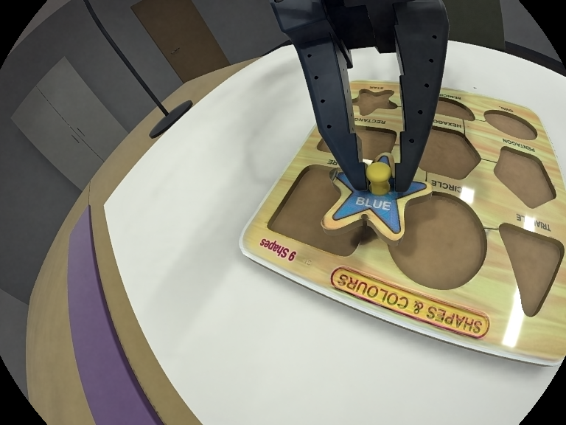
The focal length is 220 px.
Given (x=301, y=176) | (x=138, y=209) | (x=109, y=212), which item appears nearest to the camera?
(x=301, y=176)

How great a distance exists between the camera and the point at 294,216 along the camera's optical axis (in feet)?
0.39

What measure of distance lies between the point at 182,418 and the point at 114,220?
252 millimetres

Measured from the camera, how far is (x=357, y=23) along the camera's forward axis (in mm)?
60

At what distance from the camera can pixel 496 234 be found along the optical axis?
0.210 feet

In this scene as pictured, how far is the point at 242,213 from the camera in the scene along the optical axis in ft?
0.46

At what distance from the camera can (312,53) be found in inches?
2.62

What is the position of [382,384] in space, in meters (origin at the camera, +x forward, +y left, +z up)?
(0.061, -0.039, -0.068)

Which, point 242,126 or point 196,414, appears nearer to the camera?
point 196,414

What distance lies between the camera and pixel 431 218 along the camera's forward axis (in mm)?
87

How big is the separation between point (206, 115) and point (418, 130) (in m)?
0.31

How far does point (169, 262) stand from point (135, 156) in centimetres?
43.8

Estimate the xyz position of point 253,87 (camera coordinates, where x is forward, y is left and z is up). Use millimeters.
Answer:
(288, 45, 187)

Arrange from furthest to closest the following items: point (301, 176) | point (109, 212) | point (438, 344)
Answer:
point (109, 212), point (301, 176), point (438, 344)

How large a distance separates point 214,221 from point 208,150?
10.5 cm

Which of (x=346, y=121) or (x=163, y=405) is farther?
(x=163, y=405)

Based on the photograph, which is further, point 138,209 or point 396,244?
point 138,209

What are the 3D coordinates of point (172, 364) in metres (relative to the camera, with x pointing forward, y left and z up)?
(0.095, 0.065, -0.089)

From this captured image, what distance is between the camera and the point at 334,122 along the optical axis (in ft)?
0.23

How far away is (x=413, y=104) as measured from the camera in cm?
5.5

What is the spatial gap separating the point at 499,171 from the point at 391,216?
0.297 ft

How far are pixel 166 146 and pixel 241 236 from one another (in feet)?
0.86

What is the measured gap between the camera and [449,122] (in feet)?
0.35
